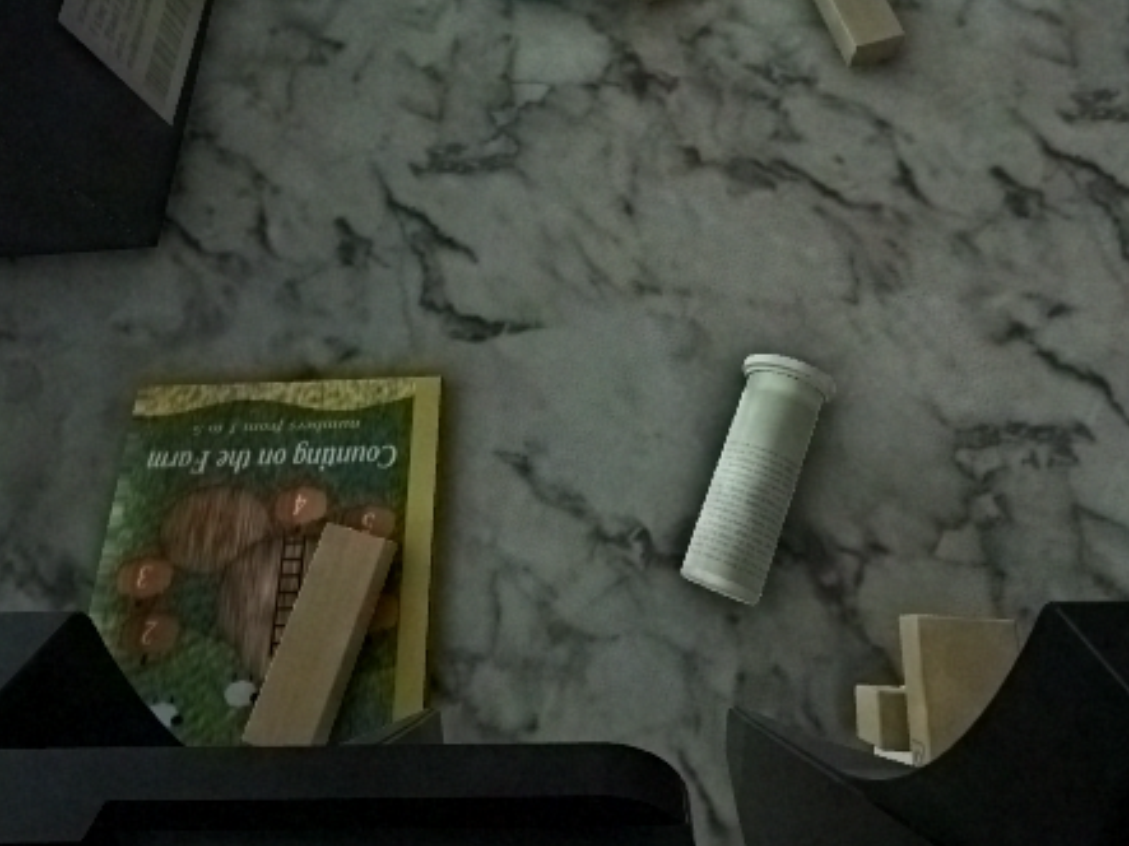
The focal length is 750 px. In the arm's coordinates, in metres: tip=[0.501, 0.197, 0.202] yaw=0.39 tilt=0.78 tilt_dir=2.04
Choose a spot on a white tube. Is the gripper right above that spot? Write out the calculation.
White tube: at (732, 551)
Where the gripper would land: (618, 684)
Offset right in the picture ≈ 0.042 m
Offset up in the picture ≈ 0.042 m
Picture right, in the arm's axes = (cos(yaw), sin(yaw)) = (cos(0.39), sin(0.39)) = (0.925, 0.380)
Picture up, in the arm's axes = (-sin(yaw), cos(yaw)) = (-0.380, 0.925)
Move = offset right × picture right + offset up × picture up = 0.042 × (0.925, 0.380) + 0.042 × (-0.380, 0.925) = (0.023, 0.055) m
New position = tip + move = (0.501, 0.197) + (0.023, 0.055) = (0.524, 0.252) m
Length of the move = √(0.023² + 0.055²) = 0.060 m
Lined up (within 0.02 m)? 0.060 ≥ 0.02, so no
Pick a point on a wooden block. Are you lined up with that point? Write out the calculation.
Wooden block: at (317, 653)
Where the gripper would land: (618, 684)
Offset right in the picture ≈ -0.102 m
Offset up in the picture ≈ 0.012 m
Picture right, in the arm's axes = (cos(yaw), sin(yaw)) = (cos(0.39), sin(0.39)) = (0.925, 0.380)
Picture up, in the arm's axes = (-sin(yaw), cos(yaw)) = (-0.380, 0.925)
Move = offset right × picture right + offset up × picture up = -0.102 × (0.925, 0.380) + 0.012 × (-0.380, 0.925) = (-0.099, -0.028) m
New position = tip + move = (0.501, 0.197) + (-0.099, -0.028) = (0.402, 0.169) m
Length of the move = √((-0.099)² + (-0.028)²) = 0.103 m
Lined up (within 0.02 m)? 0.103 ≥ 0.02, so no
